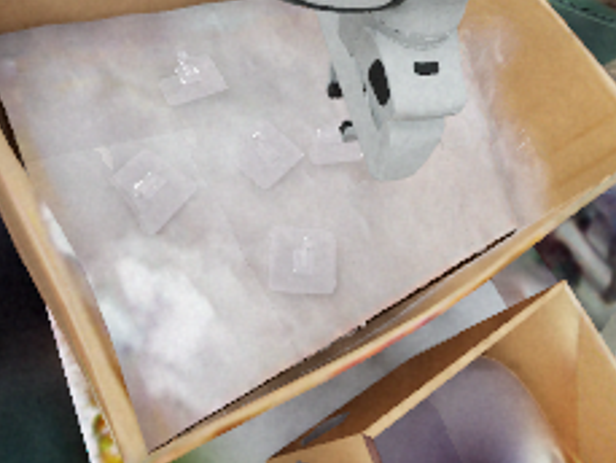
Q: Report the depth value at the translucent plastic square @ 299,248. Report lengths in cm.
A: 49.9 centimeters
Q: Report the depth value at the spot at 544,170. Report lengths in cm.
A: 65.5 centimeters
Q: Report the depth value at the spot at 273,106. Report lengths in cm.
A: 55.2 centimeters
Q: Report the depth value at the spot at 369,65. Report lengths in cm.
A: 37.9 centimeters
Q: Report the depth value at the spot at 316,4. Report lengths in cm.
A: 30.4 centimeters
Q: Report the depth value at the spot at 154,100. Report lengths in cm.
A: 50.7 centimeters
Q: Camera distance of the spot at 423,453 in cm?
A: 54.7 centimeters
